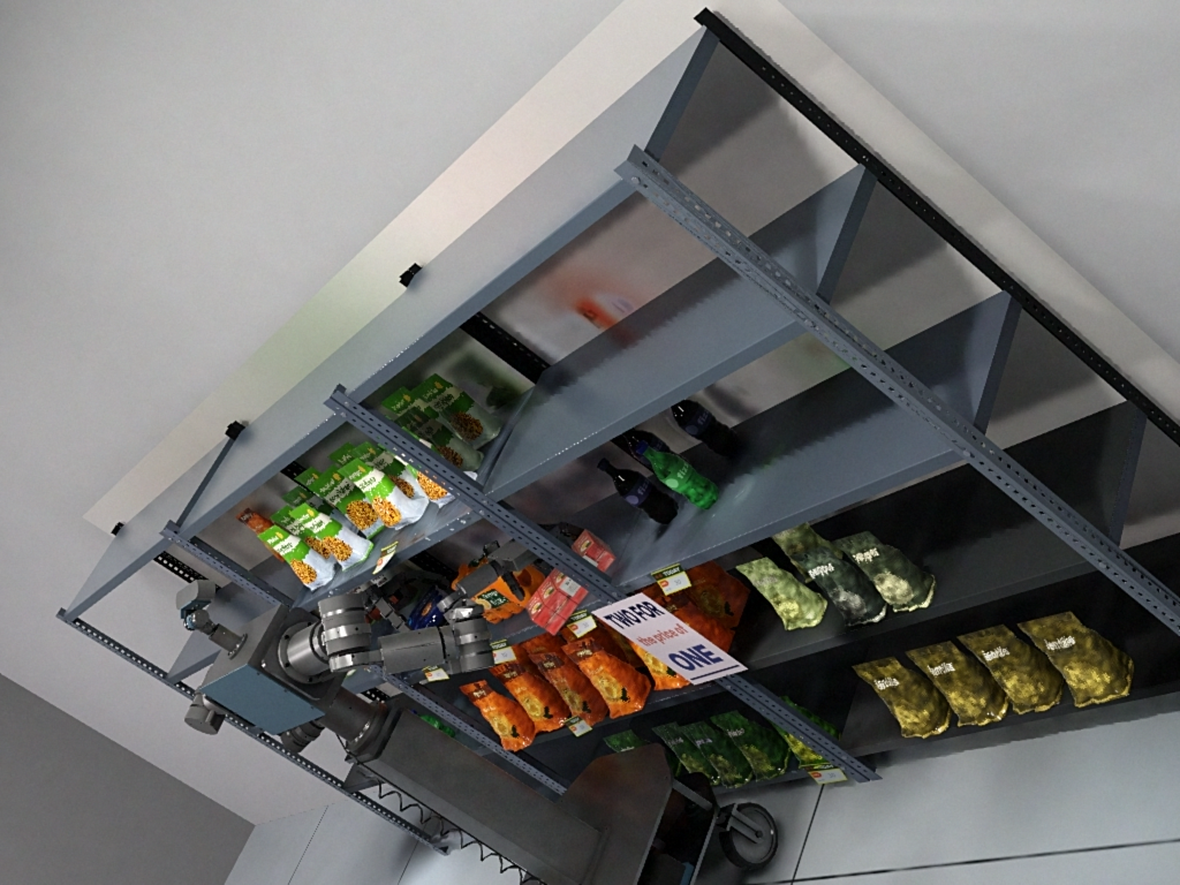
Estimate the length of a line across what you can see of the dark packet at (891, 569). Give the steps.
Real size ≈ 20.6 cm
Opposite edges: (859, 533), (926, 607)
Apparent size = √((926 - 859)² + (607 - 533)²) = 100 px
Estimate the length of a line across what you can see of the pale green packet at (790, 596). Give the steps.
Real size ≈ 19.6 cm
Opposite edges: (760, 558), (814, 625)
Apparent size = √((814 - 760)² + (625 - 558)²) = 86 px
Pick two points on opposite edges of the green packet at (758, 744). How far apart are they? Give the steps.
Real size ≈ 21.2 cm
Opposite edges: (734, 711), (781, 775)
Apparent size = √((781 - 734)² + (775 - 711)²) = 79 px
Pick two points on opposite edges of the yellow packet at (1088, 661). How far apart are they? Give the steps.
Real size ≈ 21.3 cm
Opposite edges: (1055, 615), (1115, 699)
Apparent size = √((1115 - 1055)² + (699 - 615)²) = 103 px
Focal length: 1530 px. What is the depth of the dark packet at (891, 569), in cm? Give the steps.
Depth = focal length × real size / apparent size = 1530 × 20.6 / 100 = 315.2 cm
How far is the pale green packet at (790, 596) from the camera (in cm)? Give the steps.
Depth = focal length × real size / apparent size = 1530 × 19.6 / 86 = 348.7 cm
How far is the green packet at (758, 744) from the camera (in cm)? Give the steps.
Depth = focal length × real size / apparent size = 1530 × 21.2 / 79 = 410.6 cm
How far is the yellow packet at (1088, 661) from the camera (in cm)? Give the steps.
Depth = focal length × real size / apparent size = 1530 × 21.3 / 103 = 316.4 cm
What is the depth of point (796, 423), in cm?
324.3
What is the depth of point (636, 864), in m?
3.624
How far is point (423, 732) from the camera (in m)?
3.644
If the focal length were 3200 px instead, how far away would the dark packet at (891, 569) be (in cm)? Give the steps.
Depth = focal length × real size / apparent size = 3200 × 20.6 / 100 = 659.2 cm
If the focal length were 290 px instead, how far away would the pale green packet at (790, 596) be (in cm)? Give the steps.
Depth = focal length × real size / apparent size = 290 × 19.6 / 86 = 66.1 cm
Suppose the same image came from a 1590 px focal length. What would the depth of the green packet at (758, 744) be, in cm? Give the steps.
Depth = focal length × real size / apparent size = 1590 × 21.2 / 79 = 426.7 cm
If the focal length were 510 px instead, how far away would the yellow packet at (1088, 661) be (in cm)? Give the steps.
Depth = focal length × real size / apparent size = 510 × 21.3 / 103 = 105.5 cm
